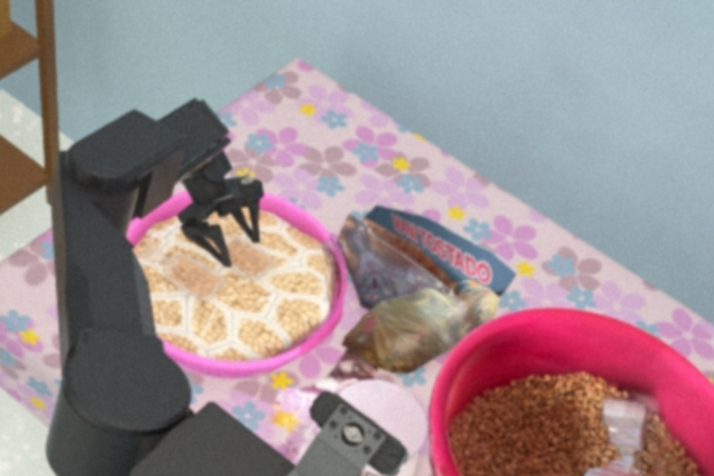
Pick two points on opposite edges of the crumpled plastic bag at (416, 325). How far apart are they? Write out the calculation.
Actual size: about 22.2 cm
Edges: (360, 355), (488, 288)
Size in the image = sqrt((488 - 360)^2 + (355 - 288)^2) = 144 px
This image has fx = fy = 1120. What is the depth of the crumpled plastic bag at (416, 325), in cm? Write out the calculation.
Distance = focal length * actual size / size in the image = 1120 * 22.2 / 144 = 172.7 cm
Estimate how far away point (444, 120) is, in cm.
218.6
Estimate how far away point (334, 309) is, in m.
1.634
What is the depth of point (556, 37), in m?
1.909
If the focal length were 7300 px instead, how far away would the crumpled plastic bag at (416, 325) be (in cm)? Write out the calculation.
Distance = focal length * actual size / size in the image = 7300 * 22.2 / 144 = 1125.4 cm
